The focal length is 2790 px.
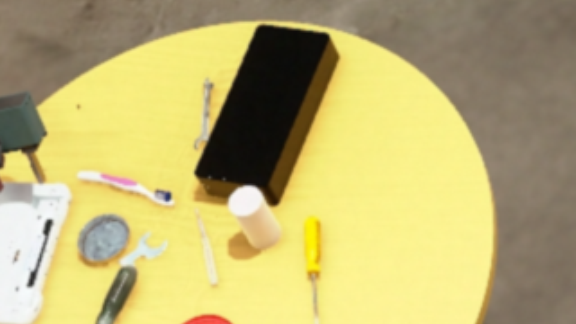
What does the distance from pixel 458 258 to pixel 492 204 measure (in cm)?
10.5

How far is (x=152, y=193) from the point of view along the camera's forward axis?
449.5 cm

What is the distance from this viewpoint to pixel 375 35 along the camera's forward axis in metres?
5.52

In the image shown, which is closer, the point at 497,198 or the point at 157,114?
the point at 157,114

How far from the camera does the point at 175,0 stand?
5733mm

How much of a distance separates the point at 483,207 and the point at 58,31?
1.72 m

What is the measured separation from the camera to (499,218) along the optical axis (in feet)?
17.03

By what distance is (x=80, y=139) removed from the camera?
461.7 centimetres

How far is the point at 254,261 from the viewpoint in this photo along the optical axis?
4.37 metres

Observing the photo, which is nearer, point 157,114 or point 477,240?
point 477,240

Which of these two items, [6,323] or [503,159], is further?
[503,159]

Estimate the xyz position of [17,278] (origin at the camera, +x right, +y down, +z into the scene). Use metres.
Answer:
(-0.434, 0.186, 4.475)

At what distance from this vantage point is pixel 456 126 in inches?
172.97

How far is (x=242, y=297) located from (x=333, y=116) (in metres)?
0.35

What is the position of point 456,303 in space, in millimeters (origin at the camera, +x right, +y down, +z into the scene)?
(253, 213, 4213)

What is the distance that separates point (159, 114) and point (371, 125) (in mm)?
376

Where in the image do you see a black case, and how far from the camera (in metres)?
(260, 139), 4.420 metres

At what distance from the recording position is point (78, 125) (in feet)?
15.21
